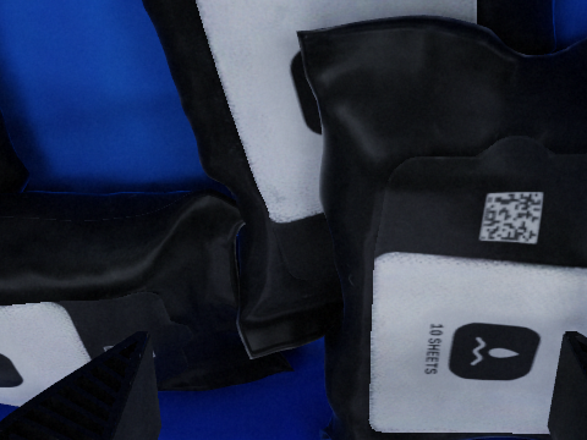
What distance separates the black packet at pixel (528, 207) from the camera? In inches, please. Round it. 6 in
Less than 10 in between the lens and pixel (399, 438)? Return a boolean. true
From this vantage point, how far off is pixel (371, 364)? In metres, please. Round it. 0.19 m
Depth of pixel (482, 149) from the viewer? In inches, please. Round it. 6 in
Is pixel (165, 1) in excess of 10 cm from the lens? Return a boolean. true
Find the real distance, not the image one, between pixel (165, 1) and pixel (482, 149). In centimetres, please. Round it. 7 cm
